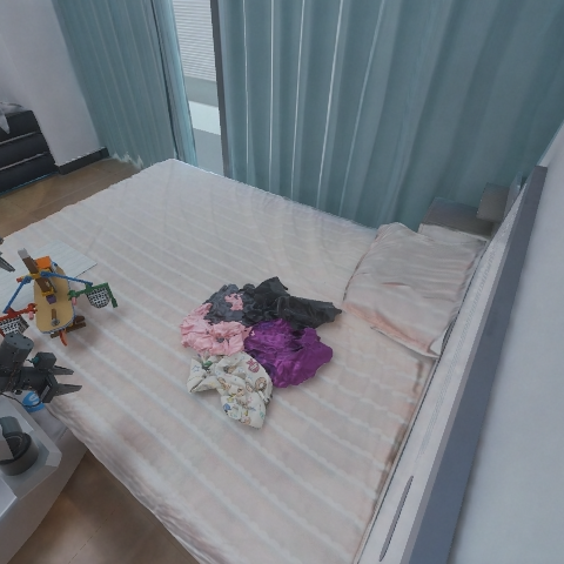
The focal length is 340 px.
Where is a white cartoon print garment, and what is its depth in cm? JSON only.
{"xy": [242, 395], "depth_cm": 102.7}
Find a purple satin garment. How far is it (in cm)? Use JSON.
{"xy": [293, 355], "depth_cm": 108.2}
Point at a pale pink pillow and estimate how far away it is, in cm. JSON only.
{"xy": [396, 295], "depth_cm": 124.9}
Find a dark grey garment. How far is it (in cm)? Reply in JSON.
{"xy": [226, 309], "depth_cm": 123.5}
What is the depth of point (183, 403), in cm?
105.9
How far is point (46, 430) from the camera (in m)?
1.155
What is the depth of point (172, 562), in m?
1.089
